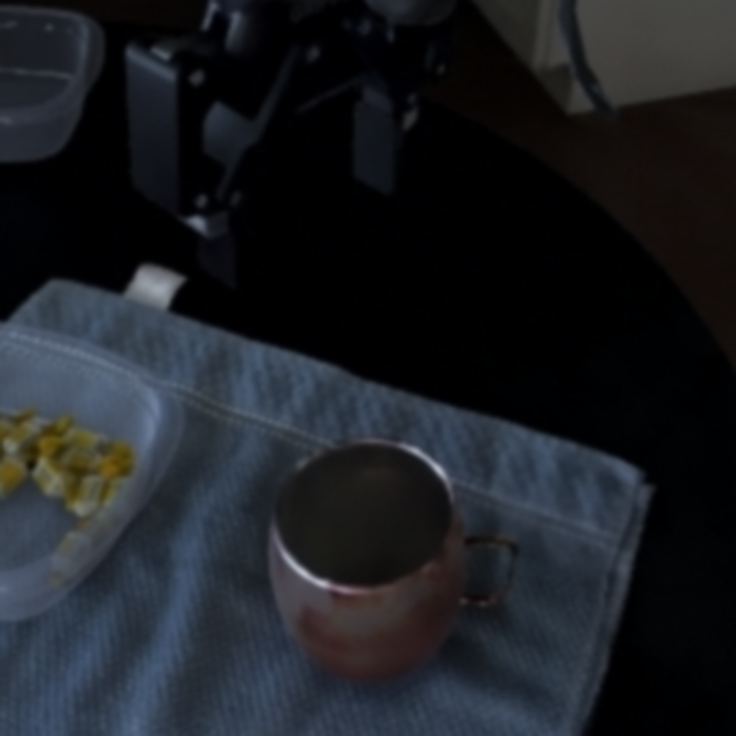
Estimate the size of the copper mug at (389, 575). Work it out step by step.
True size ≈ 10.5 cm
Edges: (290, 472), (447, 635)
Size in the image = √((447 - 290)² + (635 - 472)²) = 226 px
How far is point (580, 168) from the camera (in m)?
2.332
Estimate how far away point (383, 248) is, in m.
0.901
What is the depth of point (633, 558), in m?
0.686
